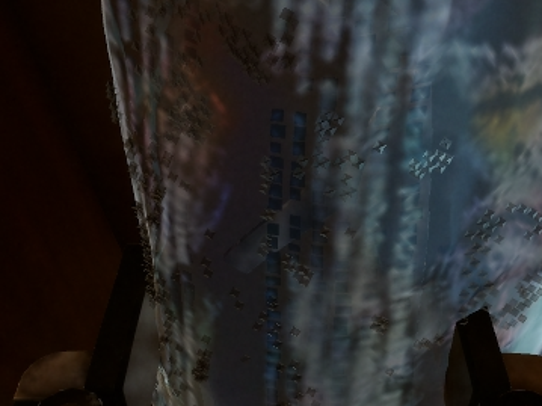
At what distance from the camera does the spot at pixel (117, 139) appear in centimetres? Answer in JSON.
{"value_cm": 20.2}
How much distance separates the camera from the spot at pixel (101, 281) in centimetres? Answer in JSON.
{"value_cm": 20.5}
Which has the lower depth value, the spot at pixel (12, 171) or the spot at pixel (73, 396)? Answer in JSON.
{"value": "spot at pixel (73, 396)"}
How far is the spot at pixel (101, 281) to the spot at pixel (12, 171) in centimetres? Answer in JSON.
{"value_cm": 5.7}
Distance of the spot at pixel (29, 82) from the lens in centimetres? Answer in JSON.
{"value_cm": 17.7}
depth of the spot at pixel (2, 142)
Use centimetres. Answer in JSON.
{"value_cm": 15.6}
